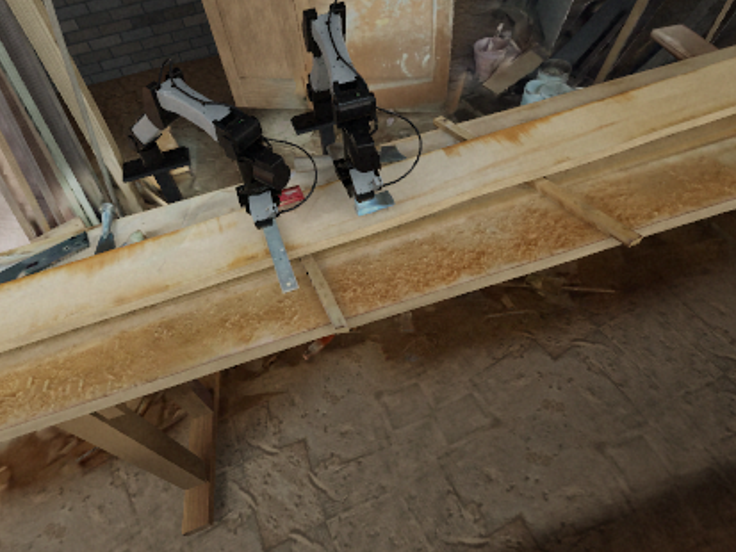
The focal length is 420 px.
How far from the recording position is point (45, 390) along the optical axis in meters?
0.878

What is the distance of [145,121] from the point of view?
3.389 feet

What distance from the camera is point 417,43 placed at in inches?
92.60

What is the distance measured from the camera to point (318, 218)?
1078mm

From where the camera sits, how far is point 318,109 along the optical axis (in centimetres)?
129.3

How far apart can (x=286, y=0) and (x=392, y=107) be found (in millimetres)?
860

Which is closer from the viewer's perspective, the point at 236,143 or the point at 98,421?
the point at 236,143

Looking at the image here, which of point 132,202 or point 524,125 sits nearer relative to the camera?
point 524,125

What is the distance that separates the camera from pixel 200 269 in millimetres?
994

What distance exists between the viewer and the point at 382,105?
2672 mm

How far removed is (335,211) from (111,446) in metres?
0.857

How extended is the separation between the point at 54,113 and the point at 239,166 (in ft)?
5.146

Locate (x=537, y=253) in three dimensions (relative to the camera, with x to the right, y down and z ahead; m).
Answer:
(0.394, -0.056, 1.050)

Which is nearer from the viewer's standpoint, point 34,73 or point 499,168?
point 499,168

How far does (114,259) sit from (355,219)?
621 mm

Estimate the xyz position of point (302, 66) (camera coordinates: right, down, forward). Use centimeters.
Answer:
(-41.6, -128.3, 252.5)

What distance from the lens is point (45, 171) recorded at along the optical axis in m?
1.861
